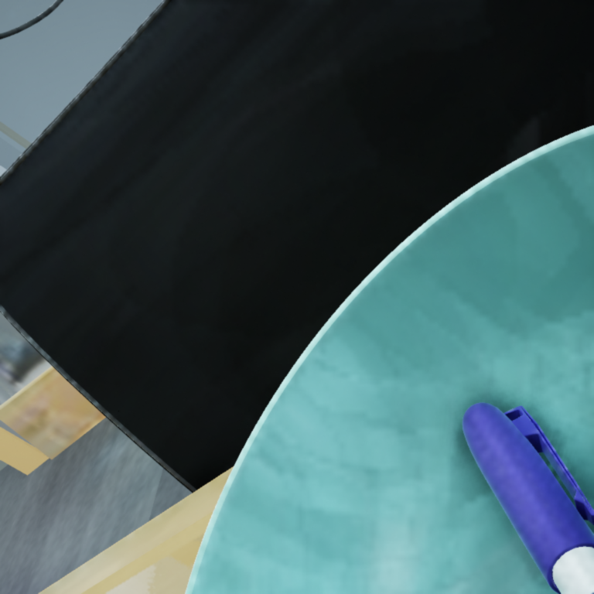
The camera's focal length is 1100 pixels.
Could you check which is nearer to the camera, the spot at x=271, y=44 or the spot at x=305, y=389?
A. the spot at x=305, y=389
B. the spot at x=271, y=44
A
Measure the spot at x=305, y=389 to the spot at x=13, y=303, straight line.
A. 23 centimetres
B. 40 centimetres
C. 13 centimetres
A
For this image, determine the depth of the spot at x=13, y=303.
A. 47 centimetres
B. 82 centimetres
C. 143 centimetres
A
